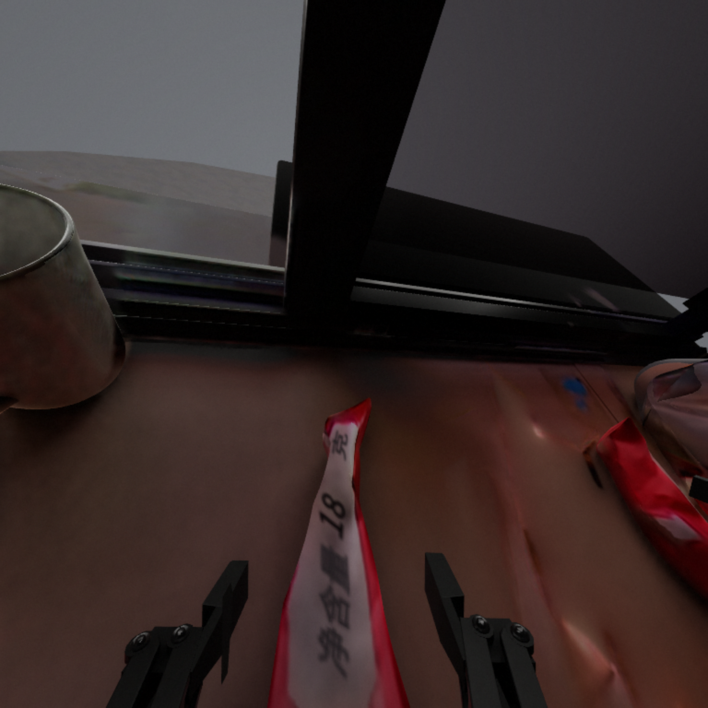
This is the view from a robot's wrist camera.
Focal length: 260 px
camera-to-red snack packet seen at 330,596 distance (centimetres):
11.4
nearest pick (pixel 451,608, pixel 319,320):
pixel 451,608
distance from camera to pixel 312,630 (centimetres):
10.9
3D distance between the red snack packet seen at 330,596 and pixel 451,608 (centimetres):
5.8
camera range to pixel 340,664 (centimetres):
10.3
